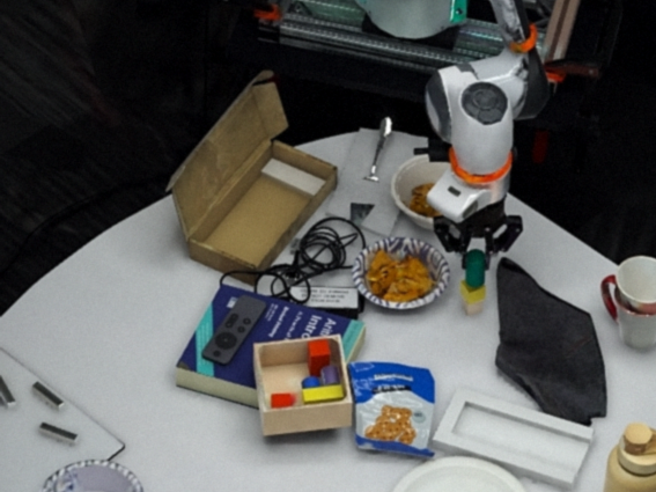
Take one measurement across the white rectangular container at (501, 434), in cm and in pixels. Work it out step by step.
True span ≈ 22.1 cm
Edges: (443, 416), (584, 460)
Span in pixels = √((584 − 443)² + (460 − 416)²) = 148 px
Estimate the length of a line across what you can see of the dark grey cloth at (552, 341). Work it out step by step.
True span ≈ 15.2 cm
Edges: (499, 341), (598, 341)
Span in pixels = 598 − 499 = 99 px
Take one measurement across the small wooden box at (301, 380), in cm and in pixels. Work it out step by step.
True span ≈ 14.5 cm
Edges: (297, 338), (307, 430)
Span in pixels = √((307 − 297)² + (430 − 338)²) = 93 px
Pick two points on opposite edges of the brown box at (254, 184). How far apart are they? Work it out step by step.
True span ≈ 21.9 cm
Edges: (201, 140), (303, 225)
Span in pixels = √((303 − 201)² + (225 − 140)²) = 133 px
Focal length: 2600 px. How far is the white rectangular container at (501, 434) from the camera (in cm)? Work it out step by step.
Distance from the camera = focal length × true span / span in pixels = 2600 × 22.1 / 148 = 388.2 cm
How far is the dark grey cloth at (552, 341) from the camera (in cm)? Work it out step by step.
Distance from the camera = focal length × true span / span in pixels = 2600 × 15.2 / 99 = 399.2 cm
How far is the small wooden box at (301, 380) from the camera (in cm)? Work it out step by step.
Distance from the camera = focal length × true span / span in pixels = 2600 × 14.5 / 93 = 405.4 cm
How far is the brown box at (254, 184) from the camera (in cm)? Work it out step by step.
Distance from the camera = focal length × true span / span in pixels = 2600 × 21.9 / 133 = 428.1 cm
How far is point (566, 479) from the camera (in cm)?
383.8
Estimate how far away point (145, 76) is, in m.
5.492
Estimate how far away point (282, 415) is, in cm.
380.7
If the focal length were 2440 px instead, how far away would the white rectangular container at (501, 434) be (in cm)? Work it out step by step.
Distance from the camera = focal length × true span / span in pixels = 2440 × 22.1 / 148 = 364.4 cm
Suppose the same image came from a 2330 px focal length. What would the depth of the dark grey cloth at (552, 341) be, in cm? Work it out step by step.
Distance from the camera = focal length × true span / span in pixels = 2330 × 15.2 / 99 = 357.7 cm
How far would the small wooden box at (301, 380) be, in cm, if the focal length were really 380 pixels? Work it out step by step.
Distance from the camera = focal length × true span / span in pixels = 380 × 14.5 / 93 = 59.2 cm
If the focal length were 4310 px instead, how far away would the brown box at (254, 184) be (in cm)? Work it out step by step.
Distance from the camera = focal length × true span / span in pixels = 4310 × 21.9 / 133 = 709.7 cm
